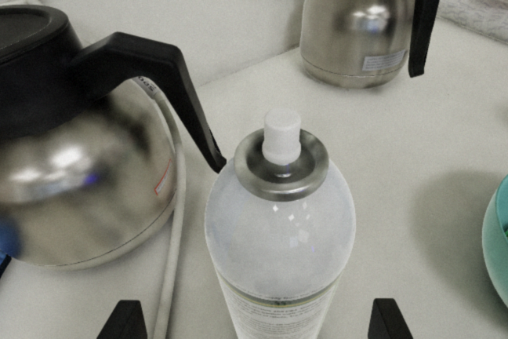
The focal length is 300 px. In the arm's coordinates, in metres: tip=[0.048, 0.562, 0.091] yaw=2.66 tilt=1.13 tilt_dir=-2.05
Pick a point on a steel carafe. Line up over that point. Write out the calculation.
Steel carafe: at (87, 120)
Where the gripper would land: below the image
Error right in the image ≈ -0.122 m
Error up in the image ≈ 0.116 m
Image right, in the arm's axes = (cos(yaw), sin(yaw)) = (cos(2.66), sin(2.66)) = (-0.886, 0.463)
Image up, in the arm's axes = (-sin(yaw), cos(yaw)) = (-0.463, -0.886)
Move = error right · image right + error up · image up = -0.122 · (-0.886, 0.463) + 0.116 · (-0.463, -0.886) = (0.054, -0.159) m
Goal = tip + move = (0.048, 0.562) + (0.054, -0.159) = (0.102, 0.403) m
Length of the move = √(0.054² + (-0.159)²) = 0.168 m
Lined up before moving (within 0.02 m)? 0.168 ≥ 0.02, so no
